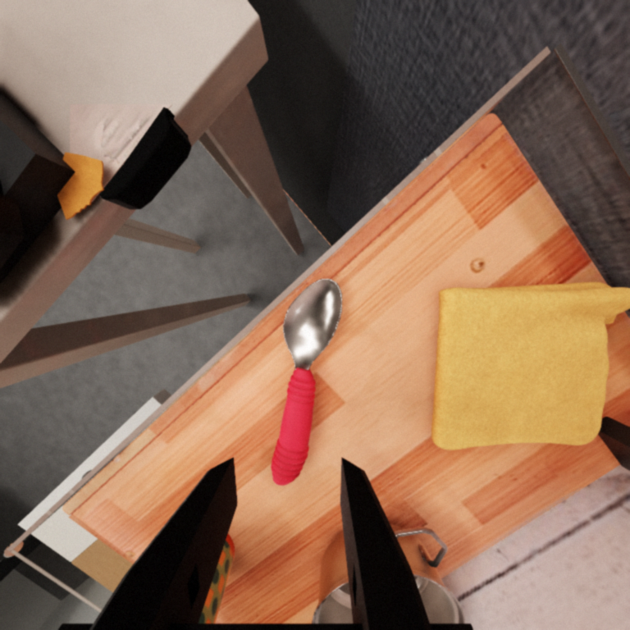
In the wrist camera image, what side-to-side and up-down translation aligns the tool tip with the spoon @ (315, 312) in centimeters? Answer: Right: 1.2 cm, up: 6.7 cm.
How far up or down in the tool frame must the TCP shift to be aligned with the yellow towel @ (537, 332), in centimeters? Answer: Up: 5.7 cm.
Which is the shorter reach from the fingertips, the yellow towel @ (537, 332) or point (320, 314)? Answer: Point (320, 314).
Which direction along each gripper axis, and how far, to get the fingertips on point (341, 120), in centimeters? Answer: Right: 4.3 cm, up: 27.3 cm, forward: 19.3 cm.
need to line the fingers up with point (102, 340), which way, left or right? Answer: Left.
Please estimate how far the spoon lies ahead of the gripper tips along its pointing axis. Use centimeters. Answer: ~5.2 cm.
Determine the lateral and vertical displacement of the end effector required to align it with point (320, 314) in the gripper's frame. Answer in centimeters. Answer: Right: 1.5 cm, up: 6.6 cm.
